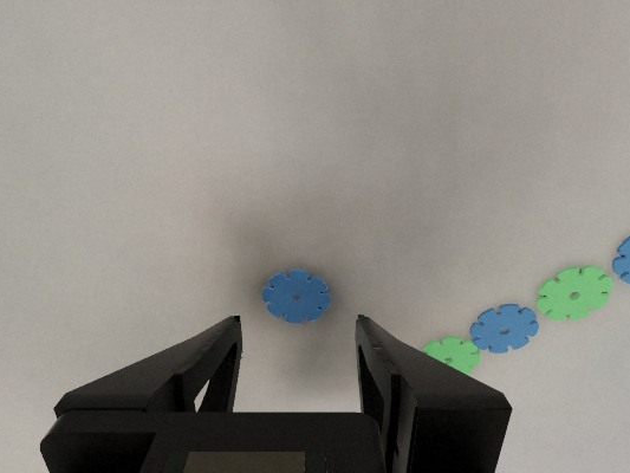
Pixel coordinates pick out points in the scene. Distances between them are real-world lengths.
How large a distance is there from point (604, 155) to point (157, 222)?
18.5 cm

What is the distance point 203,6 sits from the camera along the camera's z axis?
127 millimetres

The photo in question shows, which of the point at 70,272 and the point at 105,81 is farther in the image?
the point at 70,272

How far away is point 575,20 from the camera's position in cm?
12.5

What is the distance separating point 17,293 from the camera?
0.643 feet

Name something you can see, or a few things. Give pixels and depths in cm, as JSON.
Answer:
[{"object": "blue snowflake block", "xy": [283, 300], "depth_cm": 18.9}, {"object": "green snowflake block", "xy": [580, 303], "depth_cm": 18.3}]

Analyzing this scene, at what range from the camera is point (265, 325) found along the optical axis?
0.20m

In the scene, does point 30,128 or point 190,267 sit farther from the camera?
point 190,267

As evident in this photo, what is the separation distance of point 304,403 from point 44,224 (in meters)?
0.17

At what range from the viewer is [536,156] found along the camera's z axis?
149 mm

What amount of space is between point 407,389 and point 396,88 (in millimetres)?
101

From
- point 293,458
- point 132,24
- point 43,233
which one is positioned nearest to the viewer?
point 293,458

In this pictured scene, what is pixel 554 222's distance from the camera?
6.45 inches

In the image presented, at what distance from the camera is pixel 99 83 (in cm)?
14.1

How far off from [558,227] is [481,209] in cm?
3.6

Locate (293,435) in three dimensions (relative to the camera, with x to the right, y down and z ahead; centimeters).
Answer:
(-0.4, 4.0, 7.7)

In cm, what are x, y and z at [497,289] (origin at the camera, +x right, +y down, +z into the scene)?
(8.7, 2.5, 18.4)

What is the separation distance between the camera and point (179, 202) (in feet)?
0.54
